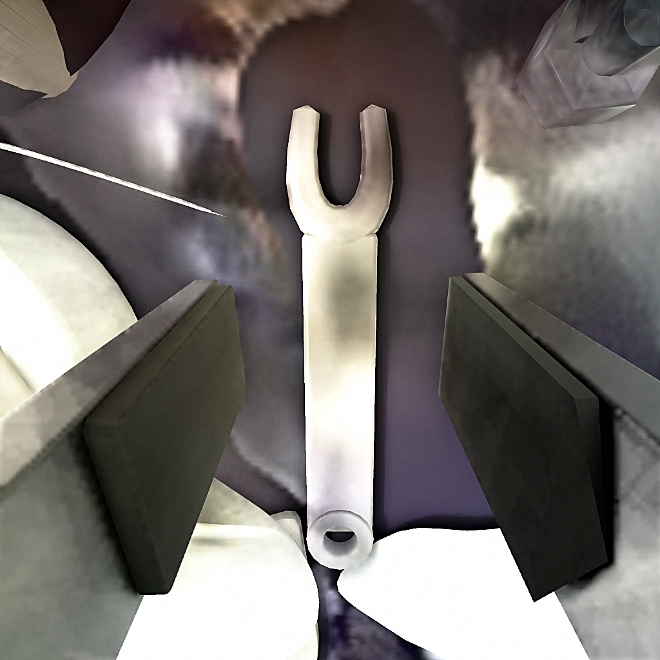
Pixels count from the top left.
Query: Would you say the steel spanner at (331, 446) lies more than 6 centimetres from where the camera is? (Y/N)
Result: Y
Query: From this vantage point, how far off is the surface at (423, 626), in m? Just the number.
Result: 0.116
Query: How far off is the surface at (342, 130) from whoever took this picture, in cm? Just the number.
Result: 9.8
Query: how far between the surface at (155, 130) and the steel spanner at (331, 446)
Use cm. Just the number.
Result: 9.6
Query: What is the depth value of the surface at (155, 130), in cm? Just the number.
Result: 9.9
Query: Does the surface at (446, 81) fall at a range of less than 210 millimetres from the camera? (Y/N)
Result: Y
